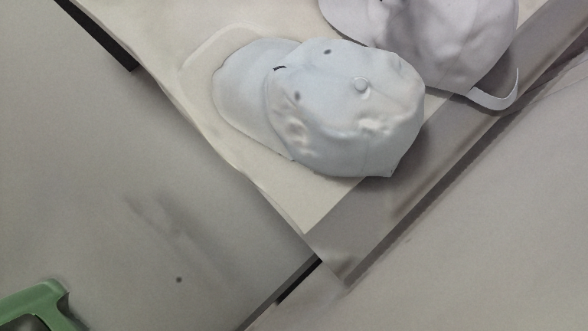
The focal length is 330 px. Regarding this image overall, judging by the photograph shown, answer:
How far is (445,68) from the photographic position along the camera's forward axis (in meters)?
0.422

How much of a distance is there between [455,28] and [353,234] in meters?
0.278

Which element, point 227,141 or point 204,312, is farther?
point 204,312

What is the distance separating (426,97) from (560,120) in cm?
15.7

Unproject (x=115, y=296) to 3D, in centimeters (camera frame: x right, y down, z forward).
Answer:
(-48.2, 35.3, 88.3)

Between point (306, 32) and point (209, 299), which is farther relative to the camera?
point (209, 299)

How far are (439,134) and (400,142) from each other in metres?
0.131

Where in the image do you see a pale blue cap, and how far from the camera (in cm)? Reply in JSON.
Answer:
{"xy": [257, 91], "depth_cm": 42.4}

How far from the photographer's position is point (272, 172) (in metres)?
0.448

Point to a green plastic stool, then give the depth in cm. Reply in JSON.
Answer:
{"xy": [11, 305], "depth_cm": 73.8}

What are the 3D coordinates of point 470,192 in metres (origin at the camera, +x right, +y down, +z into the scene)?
(0.212, 0.033, 0.393)

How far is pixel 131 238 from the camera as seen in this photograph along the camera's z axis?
91.0 cm

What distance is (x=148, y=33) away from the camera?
481 millimetres

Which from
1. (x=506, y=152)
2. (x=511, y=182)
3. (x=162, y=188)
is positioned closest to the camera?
(x=511, y=182)

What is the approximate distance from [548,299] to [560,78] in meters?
0.462

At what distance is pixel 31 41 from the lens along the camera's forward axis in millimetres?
1009

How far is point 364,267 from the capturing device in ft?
1.574

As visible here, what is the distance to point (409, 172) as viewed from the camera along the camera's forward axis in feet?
1.487

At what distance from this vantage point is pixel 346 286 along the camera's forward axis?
46.9 centimetres
